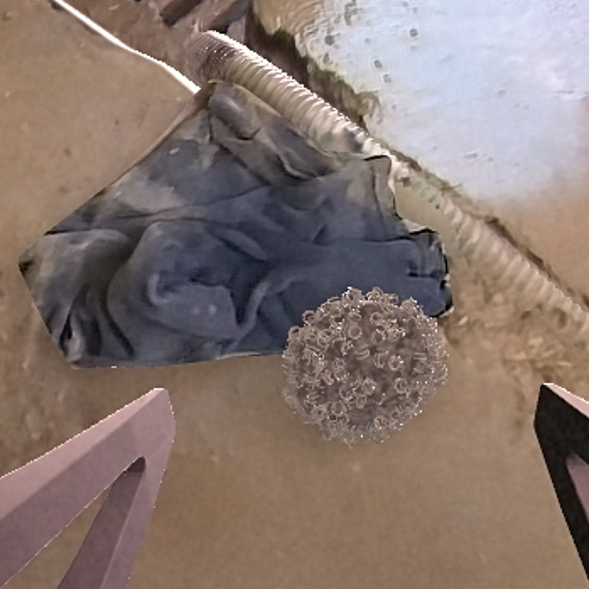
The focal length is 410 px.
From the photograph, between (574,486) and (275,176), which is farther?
(275,176)

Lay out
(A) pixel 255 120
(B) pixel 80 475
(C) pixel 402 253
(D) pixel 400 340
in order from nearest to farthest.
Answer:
(B) pixel 80 475, (D) pixel 400 340, (C) pixel 402 253, (A) pixel 255 120

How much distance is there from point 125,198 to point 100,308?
63mm

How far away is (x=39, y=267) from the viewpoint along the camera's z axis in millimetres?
236

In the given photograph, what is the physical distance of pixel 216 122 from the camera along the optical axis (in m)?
0.234

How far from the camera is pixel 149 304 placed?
0.210 metres

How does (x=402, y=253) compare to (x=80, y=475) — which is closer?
(x=80, y=475)

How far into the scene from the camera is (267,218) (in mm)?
212

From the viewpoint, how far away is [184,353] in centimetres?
21.3

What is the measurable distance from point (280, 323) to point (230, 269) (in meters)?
0.037

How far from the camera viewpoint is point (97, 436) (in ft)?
0.288

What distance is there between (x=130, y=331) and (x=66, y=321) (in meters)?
0.037

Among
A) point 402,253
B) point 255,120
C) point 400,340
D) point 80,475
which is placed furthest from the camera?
point 255,120

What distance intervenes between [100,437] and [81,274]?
153 mm

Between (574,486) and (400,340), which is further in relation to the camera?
(400,340)

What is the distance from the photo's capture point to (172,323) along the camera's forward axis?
21.0 centimetres

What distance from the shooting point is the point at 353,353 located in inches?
7.16

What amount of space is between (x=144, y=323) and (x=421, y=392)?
133 mm

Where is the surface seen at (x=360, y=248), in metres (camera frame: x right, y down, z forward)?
(0.036, -0.029, 0.207)

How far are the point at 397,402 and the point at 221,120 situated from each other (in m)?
0.180

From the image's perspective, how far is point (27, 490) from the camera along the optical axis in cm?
7.2

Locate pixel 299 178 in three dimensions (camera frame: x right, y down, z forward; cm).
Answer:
(0.5, -6.8, 21.6)

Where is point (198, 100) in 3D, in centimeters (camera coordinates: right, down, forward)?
(-5.6, -12.3, 24.1)
